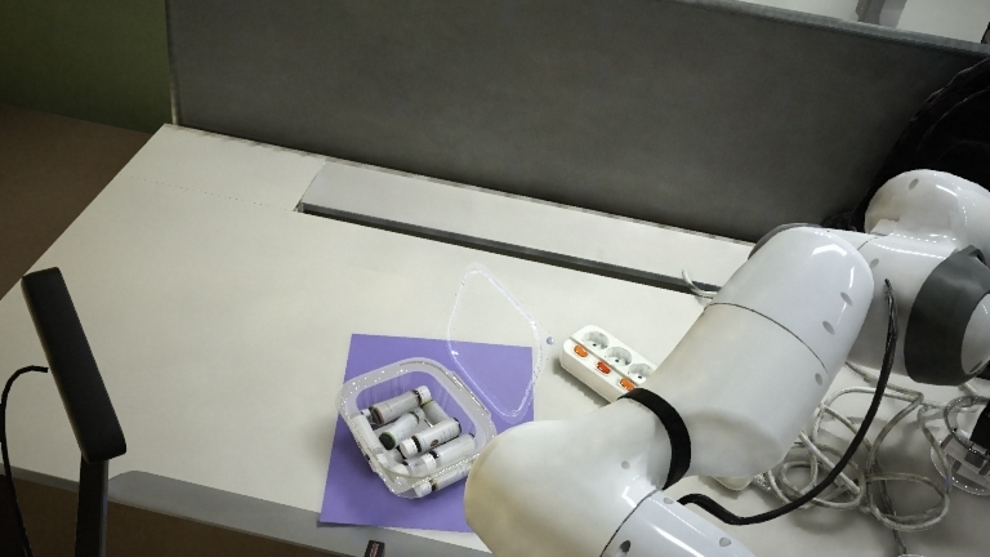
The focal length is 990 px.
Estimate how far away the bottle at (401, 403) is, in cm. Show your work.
Actual size: about 6.7 cm
Edges: (373, 418), (420, 395)
Size in the image = sqrt((420 - 373)^2 + (418 - 395)^2) = 52 px
Depth = focal length * actual size / size in the image = 990 * 6.7 / 52 = 127.6 cm
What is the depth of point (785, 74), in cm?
151.0
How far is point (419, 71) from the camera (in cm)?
163.3
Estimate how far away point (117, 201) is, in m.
1.606
